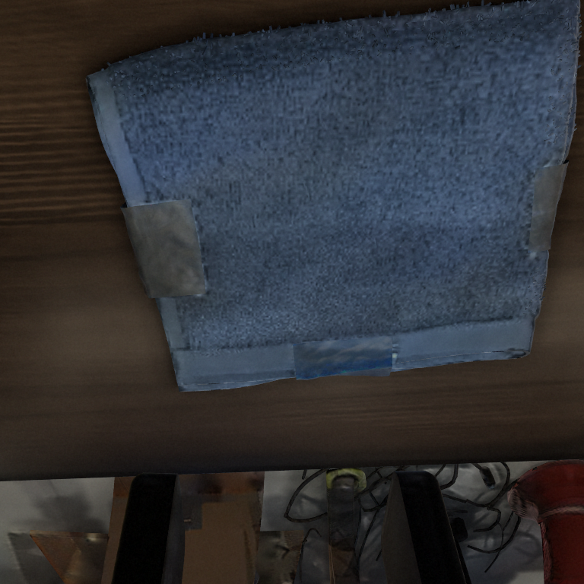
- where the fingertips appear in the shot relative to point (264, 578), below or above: above
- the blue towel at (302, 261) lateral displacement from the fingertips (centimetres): right: 1.5
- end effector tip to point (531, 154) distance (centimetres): 18.8
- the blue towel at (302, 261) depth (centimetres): 28.4
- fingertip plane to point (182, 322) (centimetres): 16.0
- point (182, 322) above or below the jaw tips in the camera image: above
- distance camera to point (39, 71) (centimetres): 23.6
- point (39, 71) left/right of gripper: left
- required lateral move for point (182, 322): left
